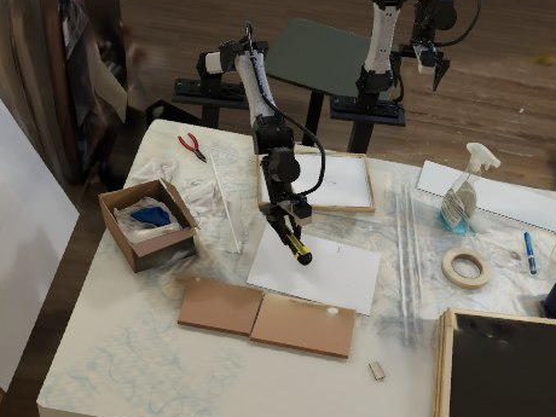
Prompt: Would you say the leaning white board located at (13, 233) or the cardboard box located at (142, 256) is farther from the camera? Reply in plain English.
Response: The farther one is the leaning white board.

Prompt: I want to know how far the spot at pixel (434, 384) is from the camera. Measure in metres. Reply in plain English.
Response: Looks like 1.64 meters.

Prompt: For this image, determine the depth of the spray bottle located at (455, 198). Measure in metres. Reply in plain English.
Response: Approximately 1.92 meters.

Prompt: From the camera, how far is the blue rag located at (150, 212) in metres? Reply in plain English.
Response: 1.79 meters.

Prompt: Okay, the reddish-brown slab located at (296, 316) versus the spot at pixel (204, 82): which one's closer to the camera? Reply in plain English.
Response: The reddish-brown slab located at (296, 316) is closest.

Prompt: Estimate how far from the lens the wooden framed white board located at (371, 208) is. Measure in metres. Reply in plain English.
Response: Its depth is about 1.97 meters.

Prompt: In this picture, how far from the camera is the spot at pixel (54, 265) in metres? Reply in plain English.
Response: Somewhere near 2.51 meters.

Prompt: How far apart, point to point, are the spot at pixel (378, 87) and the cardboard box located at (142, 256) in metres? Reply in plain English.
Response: Best guess: 0.86 meters.

